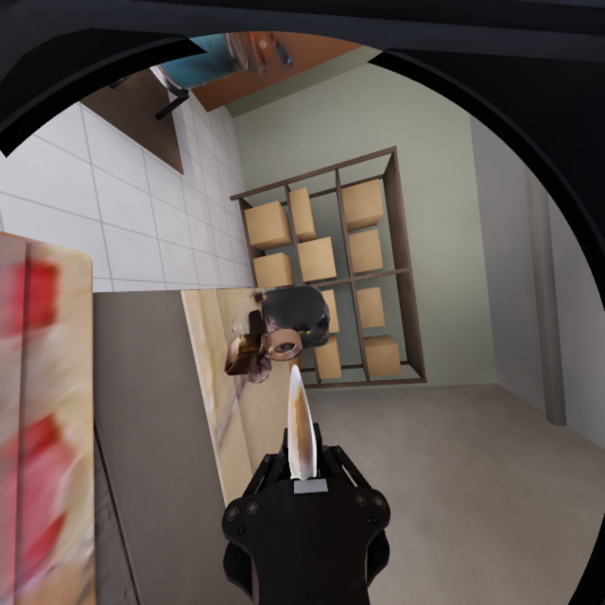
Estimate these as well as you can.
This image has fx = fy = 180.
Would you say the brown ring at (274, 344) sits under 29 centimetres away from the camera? Nope
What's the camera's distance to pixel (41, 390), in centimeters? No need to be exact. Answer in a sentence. It's roughly 18 centimetres from the lens.
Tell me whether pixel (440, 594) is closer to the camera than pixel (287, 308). Nope
